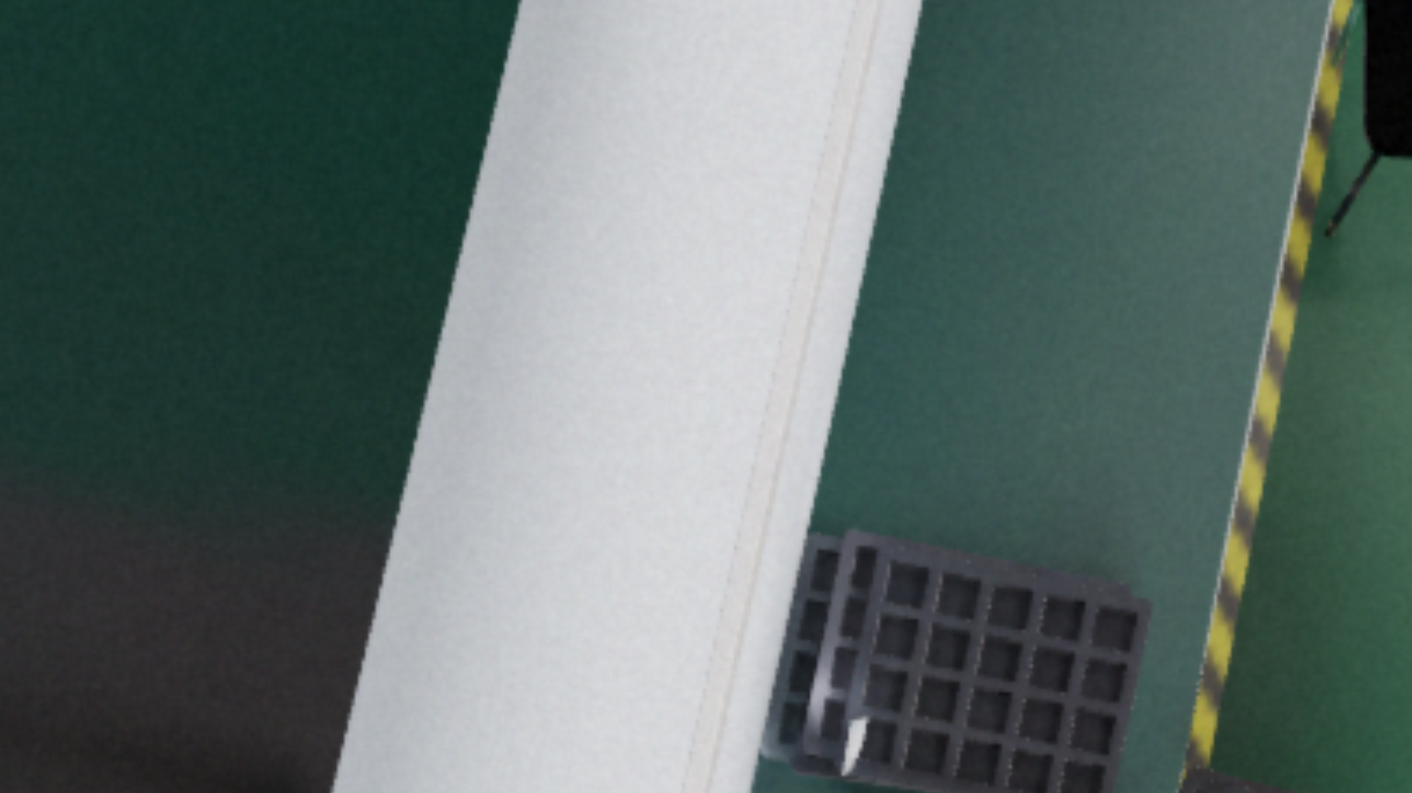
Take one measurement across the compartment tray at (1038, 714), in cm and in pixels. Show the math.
Physical size: about 36.8 cm
Edges: (856, 657), (1130, 714)
Size in the image = sqrt((1130 - 856)^2 + (714 - 657)^2) = 280 px
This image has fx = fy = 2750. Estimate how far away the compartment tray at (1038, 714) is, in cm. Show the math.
Depth = focal length * physical size / size in the image = 2750 * 36.8 / 280 = 361.4 cm
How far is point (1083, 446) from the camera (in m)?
3.799
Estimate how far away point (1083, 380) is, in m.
3.812
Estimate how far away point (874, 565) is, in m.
3.692
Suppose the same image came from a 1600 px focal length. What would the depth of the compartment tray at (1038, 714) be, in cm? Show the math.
Depth = focal length * physical size / size in the image = 1600 * 36.8 / 280 = 210.3 cm
